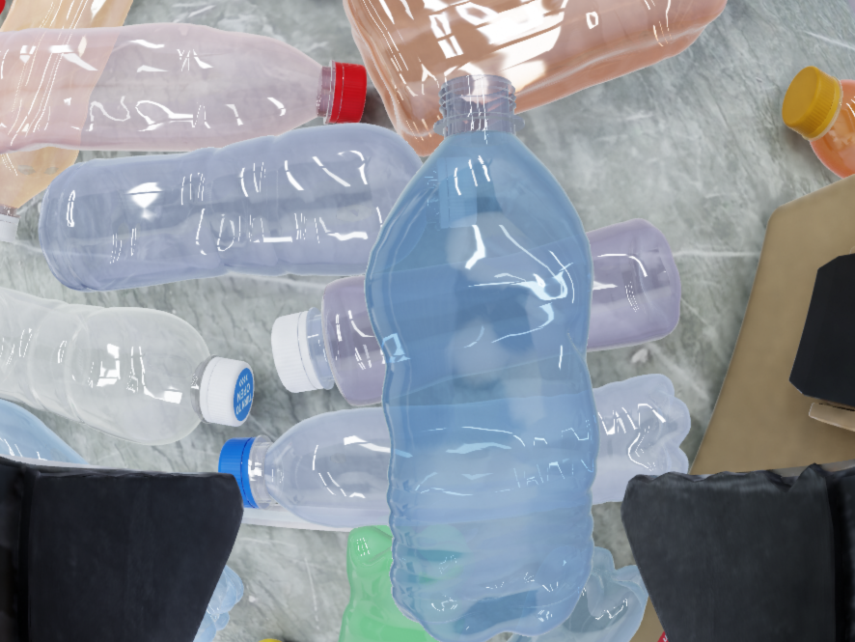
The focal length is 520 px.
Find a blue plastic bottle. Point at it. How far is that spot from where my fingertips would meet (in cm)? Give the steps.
Where the fingertips would meet: pixel (434, 475), depth: about 9.9 cm
Blue plastic bottle: pixel (485, 452), depth: about 16.2 cm
Forward = object depth - fingertip depth = 16.2 - 9.9 = 6.3 cm
Right of the fingertips: about 1.6 cm
Down from the fingertips: about 1.7 cm
Distance = sqrt(forward^2 + right^2 + down^2) = sqrt(6.3^2 + 1.6^2 + 1.7^2) = 6.7 cm
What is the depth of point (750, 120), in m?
0.250
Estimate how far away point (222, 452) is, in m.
0.212
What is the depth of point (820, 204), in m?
0.190
